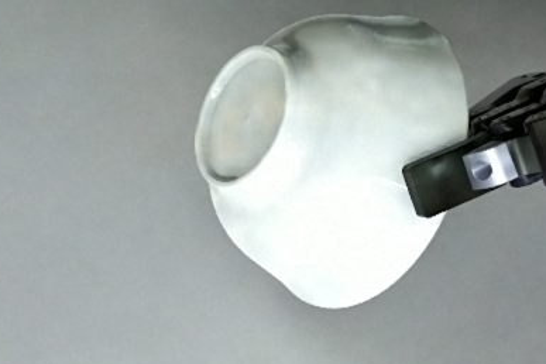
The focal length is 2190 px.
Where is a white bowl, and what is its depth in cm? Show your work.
Location: (349, 88)
Opposite edges: (331, 14), (331, 307)
Size in the image = 307 - 14 = 293 px
Actual size: about 11.8 cm
Depth = focal length * actual size / size in the image = 2190 * 11.8 / 293 = 88.2 cm
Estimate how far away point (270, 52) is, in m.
0.864
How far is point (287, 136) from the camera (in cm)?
84.6
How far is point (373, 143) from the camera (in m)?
0.842
